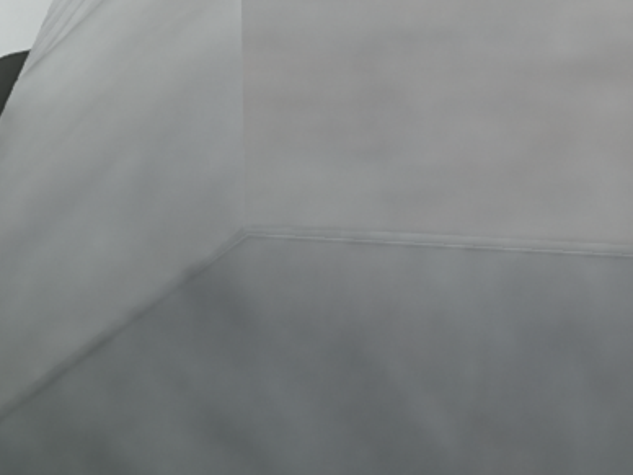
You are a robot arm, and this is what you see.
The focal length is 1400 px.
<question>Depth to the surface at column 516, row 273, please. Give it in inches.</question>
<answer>2.9 in.</answer>
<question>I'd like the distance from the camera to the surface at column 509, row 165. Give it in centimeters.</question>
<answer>7.7 cm.</answer>
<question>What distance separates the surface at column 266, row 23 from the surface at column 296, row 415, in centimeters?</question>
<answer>2.3 cm.</answer>
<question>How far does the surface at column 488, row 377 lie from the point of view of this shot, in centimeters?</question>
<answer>7.4 cm.</answer>
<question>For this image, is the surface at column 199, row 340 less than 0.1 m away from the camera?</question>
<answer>Yep.</answer>
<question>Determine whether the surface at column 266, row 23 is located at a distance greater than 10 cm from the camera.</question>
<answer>Nope.</answer>
